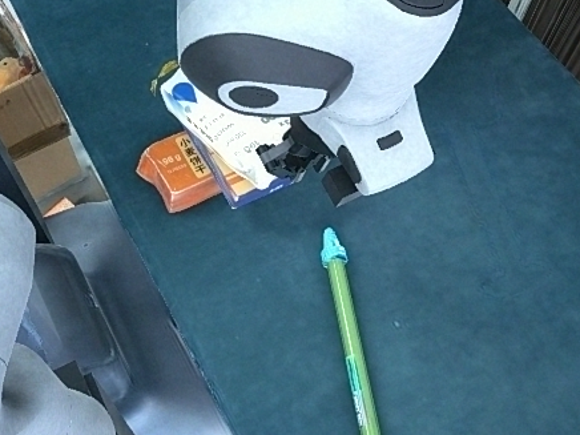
Prompt: Depth estimate for the cracker box seen at x=178, y=185, please. A rough figure will do. Tell me briefly.
Response: Depth: 36 inches.

Prompt: Give me the depth of pixel x=386, y=20. A rough figure will do. Tell me briefly.
Response: Estimated at 16 inches.

Prompt: How far away from the viewer does pixel x=180, y=108 sit? A rough figure will do. Tell me briefly.
Response: Roughly 35 inches from the viewpoint.

Prompt: Of the two, pixel x=293, y=85 and pixel x=12, y=427, which one is farther back? Tell me briefly.
Response: Farther: pixel x=12, y=427

Prompt: How far is the cracker box seen at x=178, y=185 from pixel x=241, y=103? A rough figure will do. Tell me briefly.
Response: It comes to 19 inches.

